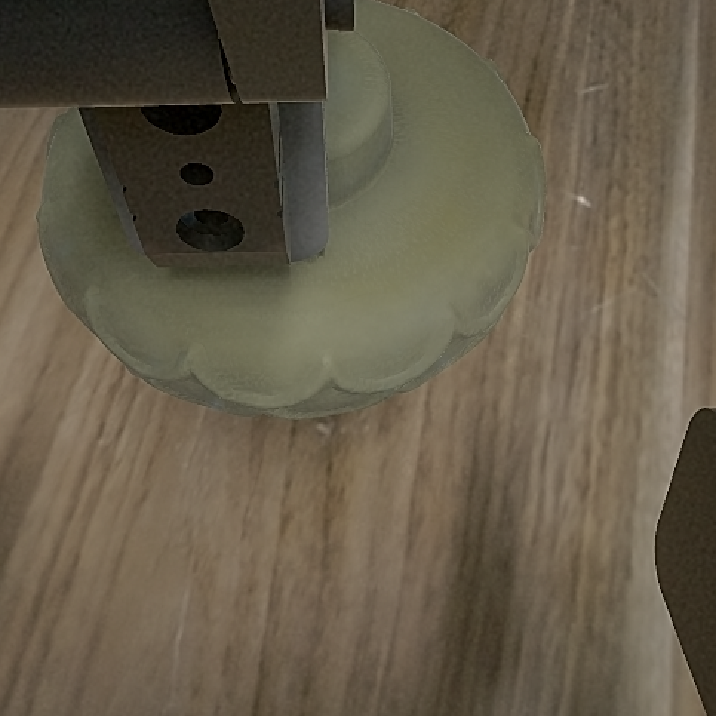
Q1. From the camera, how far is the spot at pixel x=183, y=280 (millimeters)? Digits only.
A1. 98

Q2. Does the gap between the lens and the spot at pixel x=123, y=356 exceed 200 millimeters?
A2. no

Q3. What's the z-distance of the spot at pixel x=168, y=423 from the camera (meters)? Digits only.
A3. 0.195

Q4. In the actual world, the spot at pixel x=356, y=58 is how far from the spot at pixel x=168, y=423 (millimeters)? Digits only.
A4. 114

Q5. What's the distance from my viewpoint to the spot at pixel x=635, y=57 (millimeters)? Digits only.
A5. 253

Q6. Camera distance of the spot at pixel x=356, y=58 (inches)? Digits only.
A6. 4.0

